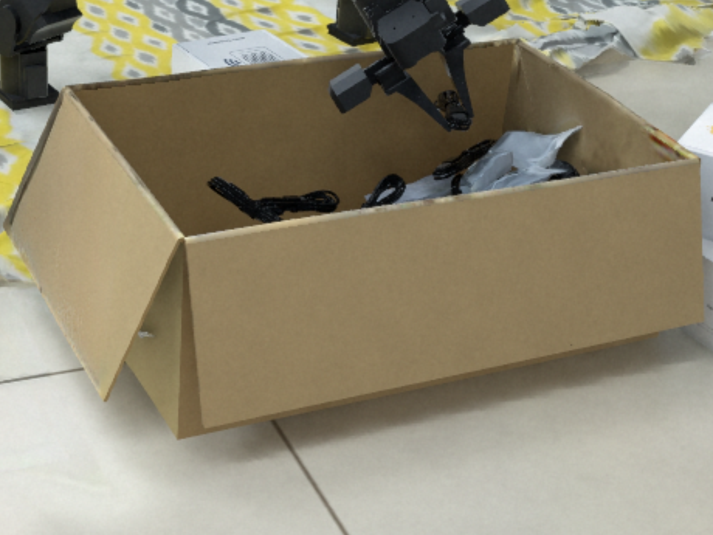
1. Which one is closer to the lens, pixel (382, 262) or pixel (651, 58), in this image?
pixel (382, 262)
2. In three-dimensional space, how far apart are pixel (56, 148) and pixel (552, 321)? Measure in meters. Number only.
0.47
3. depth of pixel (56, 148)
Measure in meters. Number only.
1.29
